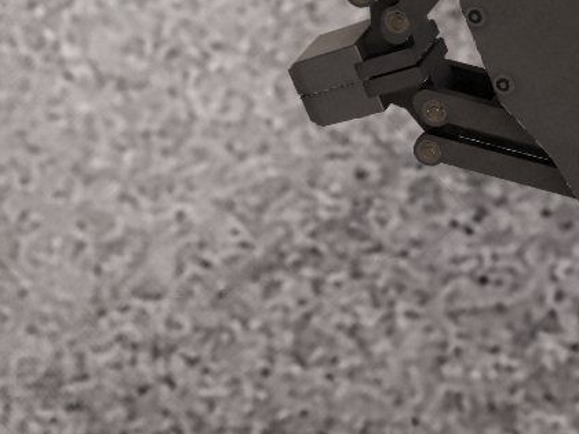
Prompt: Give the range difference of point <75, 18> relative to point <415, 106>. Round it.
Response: The depth of point <75, 18> exceeds that of point <415, 106> by 0.15 m.

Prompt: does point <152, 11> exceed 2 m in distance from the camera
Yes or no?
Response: no

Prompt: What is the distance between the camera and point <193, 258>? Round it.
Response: Measured from the camera, point <193, 258> is 0.92 m away.

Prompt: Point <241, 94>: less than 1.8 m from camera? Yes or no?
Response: yes

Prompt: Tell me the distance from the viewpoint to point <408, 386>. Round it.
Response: The camera is separated from point <408, 386> by 0.92 m.

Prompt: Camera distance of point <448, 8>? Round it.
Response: The camera is separated from point <448, 8> by 0.93 m.

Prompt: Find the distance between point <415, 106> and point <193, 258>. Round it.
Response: Point <415, 106> and point <193, 258> sit about 0.15 m from each other.

